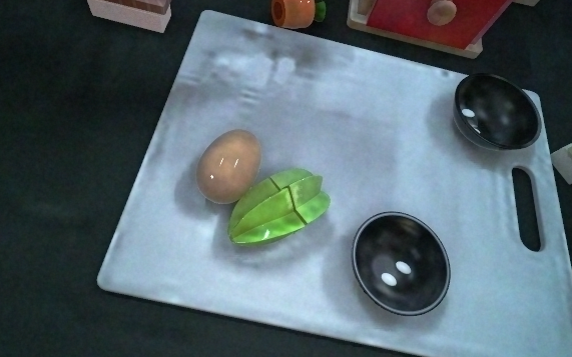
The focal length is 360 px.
Which is further into the scene, the point at (x=302, y=162) or the green star fruit at (x=266, y=224)? Format: JSON
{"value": "point at (x=302, y=162)"}
what is distance of the toy carrot at (x=305, y=8) to the camera
Use mm. Format: JSON
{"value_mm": 349}
Could you estimate how far the dark bowl at (x=421, y=272) is from the camera (mm)? Format: JSON
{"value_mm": 274}
depth check: the point at (x=416, y=33) beyond the brown egg at (x=228, y=167)? Format: JSON
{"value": true}
